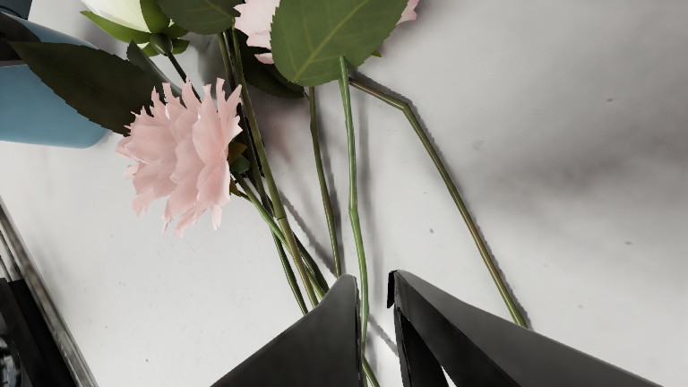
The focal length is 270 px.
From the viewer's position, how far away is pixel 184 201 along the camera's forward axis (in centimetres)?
11.5

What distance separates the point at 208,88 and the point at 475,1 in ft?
0.40

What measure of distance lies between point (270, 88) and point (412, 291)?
138 millimetres

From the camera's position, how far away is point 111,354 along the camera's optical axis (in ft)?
0.84

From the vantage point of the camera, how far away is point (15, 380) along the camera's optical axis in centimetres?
27.5

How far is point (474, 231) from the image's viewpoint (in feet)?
0.39

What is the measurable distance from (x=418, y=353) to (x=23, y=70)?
0.958 ft

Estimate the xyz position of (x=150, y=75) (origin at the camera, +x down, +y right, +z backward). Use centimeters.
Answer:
(-6.7, -11.0, -15.1)

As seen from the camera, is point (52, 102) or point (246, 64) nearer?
point (246, 64)

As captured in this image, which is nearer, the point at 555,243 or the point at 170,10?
the point at 555,243

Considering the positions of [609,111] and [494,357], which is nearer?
[494,357]

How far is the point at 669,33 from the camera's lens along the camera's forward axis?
3.72 inches

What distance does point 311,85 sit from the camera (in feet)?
0.40

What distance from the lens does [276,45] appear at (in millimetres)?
103

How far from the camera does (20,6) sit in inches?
13.38

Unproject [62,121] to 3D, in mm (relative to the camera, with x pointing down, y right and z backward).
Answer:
(-56, -219, -208)

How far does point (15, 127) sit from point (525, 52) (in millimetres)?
324
